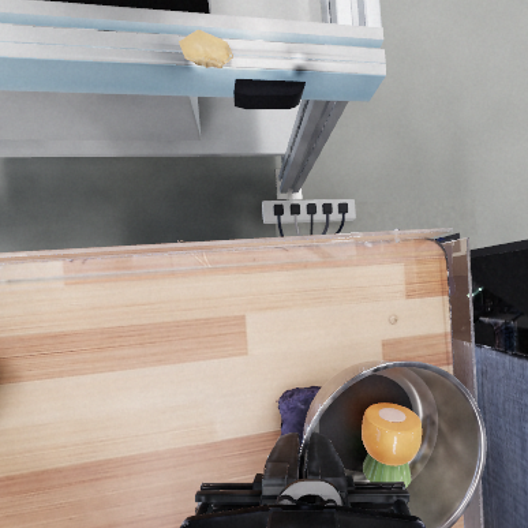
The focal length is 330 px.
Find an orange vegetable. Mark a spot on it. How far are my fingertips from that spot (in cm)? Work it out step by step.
Where the fingertips would meet: pixel (304, 450), depth ≈ 19.8 cm
Orange vegetable: pixel (390, 423), depth ≈ 20.2 cm
Ahead = object depth - fingertip depth = 20.2 - 19.8 = 0.4 cm
Right of the fingertips ≈ 5.3 cm
Down from the fingertips ≈ -1.5 cm
Straight-line distance = sqrt(ahead^2 + right^2 + down^2) = sqrt(0.4^2 + 5.3^2 + (-1.5)^2) = 5.5 cm
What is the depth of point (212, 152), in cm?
55.5
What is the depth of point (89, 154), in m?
0.521
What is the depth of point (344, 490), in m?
0.148
